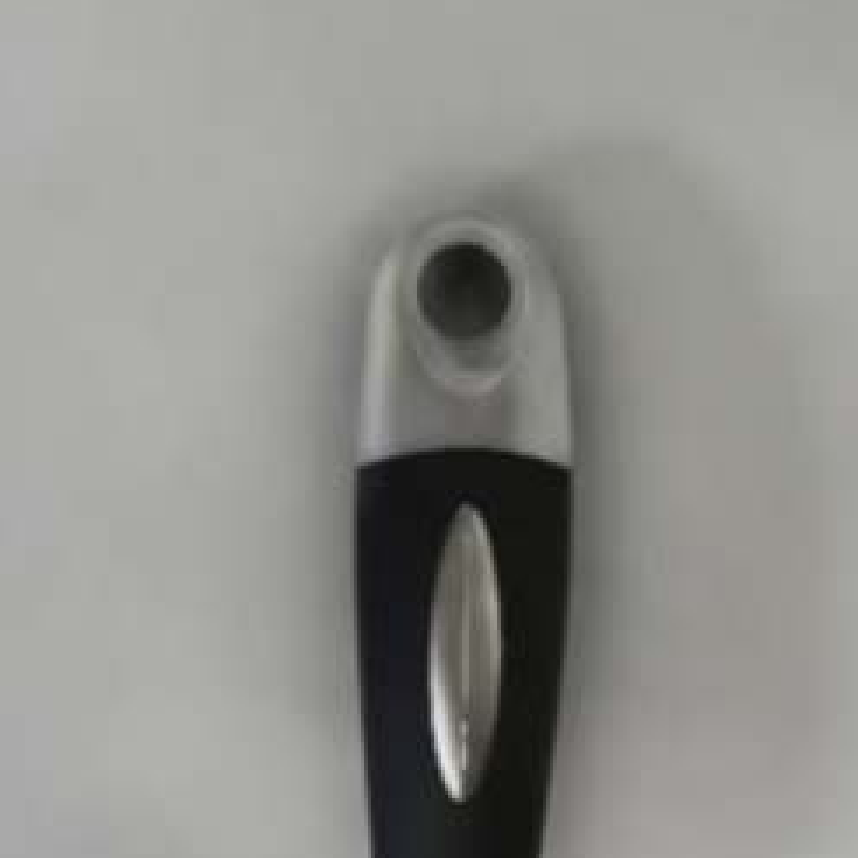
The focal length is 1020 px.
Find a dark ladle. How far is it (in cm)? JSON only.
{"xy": [478, 499], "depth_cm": 12.6}
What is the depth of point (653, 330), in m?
0.143
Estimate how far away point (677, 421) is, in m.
0.146
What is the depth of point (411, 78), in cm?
13.5
